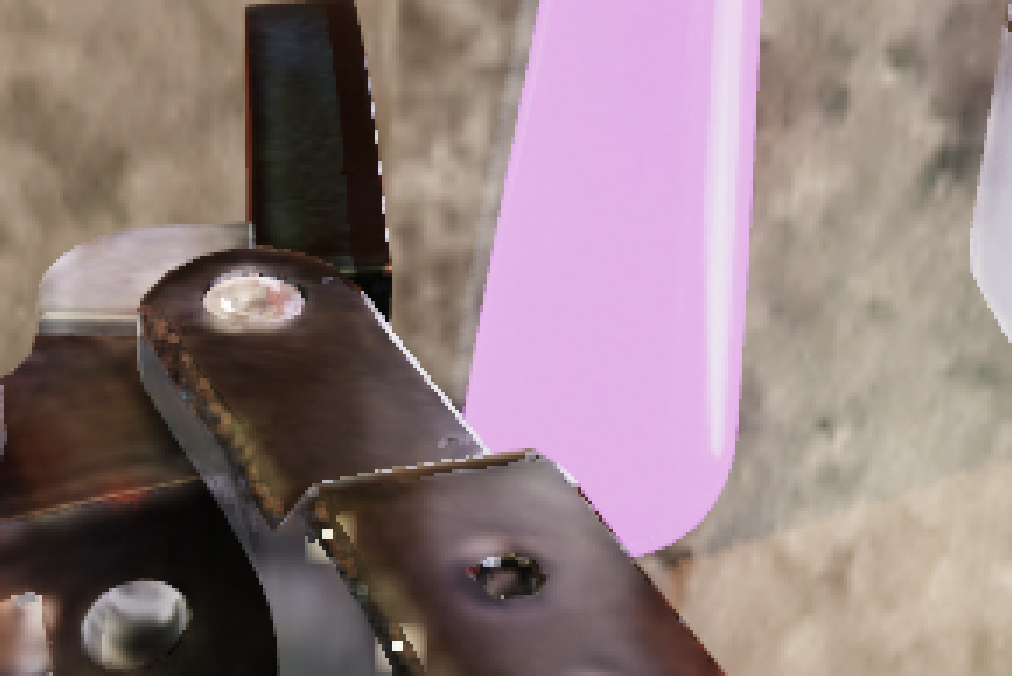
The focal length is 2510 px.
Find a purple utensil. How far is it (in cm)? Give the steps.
Pixel: (611, 401)
Opposite edges: (522, 92), (756, 121)
Apparent size = √((756 - 522)² + (121 - 92)²) = 236 px
Physical size ≈ 1.8 cm
Distance = focal length × physical size / apparent size = 2510 × 1.8 / 236 = 19.1 cm
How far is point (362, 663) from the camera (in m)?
0.095
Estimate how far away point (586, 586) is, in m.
0.095
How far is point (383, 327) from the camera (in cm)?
12.0
